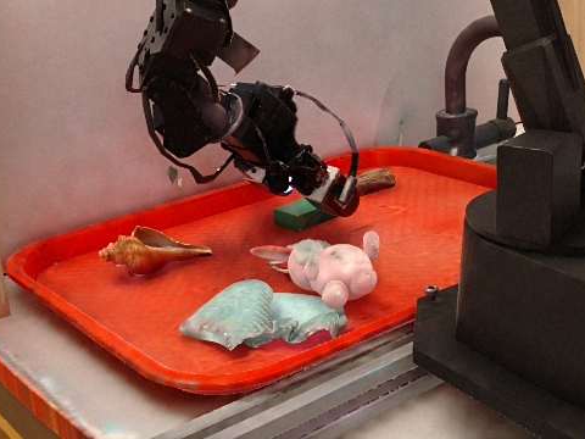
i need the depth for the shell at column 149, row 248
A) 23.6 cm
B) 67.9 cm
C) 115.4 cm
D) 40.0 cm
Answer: B
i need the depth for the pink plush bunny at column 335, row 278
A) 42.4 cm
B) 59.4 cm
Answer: B
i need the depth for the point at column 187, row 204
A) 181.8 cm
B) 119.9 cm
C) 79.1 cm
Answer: C
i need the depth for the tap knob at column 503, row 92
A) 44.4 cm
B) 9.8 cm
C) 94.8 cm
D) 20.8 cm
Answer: C
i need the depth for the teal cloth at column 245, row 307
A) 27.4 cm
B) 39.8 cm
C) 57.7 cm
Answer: C
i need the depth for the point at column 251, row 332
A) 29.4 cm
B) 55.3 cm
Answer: B
